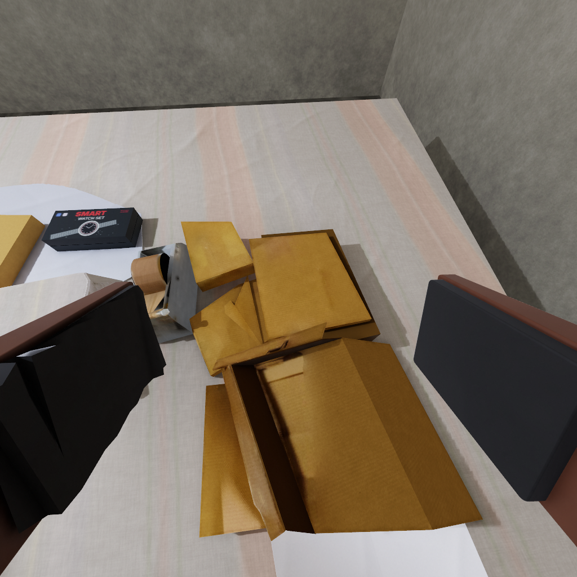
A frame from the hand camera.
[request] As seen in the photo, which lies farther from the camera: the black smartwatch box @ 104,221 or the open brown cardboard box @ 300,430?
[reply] the black smartwatch box
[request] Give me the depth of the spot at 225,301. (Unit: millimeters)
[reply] ~519 mm
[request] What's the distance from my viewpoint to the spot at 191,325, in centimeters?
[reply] ~49.6 cm
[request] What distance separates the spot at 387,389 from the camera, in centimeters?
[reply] ~40.1 cm
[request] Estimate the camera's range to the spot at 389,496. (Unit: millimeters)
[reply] ~303 mm
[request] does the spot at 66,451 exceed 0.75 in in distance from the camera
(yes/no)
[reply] yes
